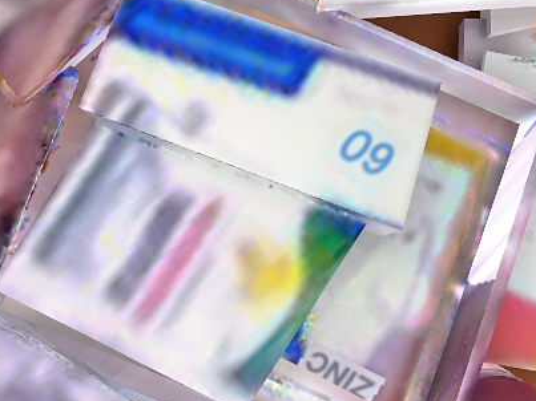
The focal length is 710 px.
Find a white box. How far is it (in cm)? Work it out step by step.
Location: (226, 98)
Edge pixels: (99, 52), (419, 161)
Size in the image = √((419 - 99)² + (161 - 52)²) = 338 px
Actual size ≈ 9.8 cm
Depth = focal length × actual size / size in the image = 710 × 9.8 / 338 = 20.6 cm
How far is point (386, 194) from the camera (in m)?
0.203
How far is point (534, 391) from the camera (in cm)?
22.2
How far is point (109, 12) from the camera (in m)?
0.221
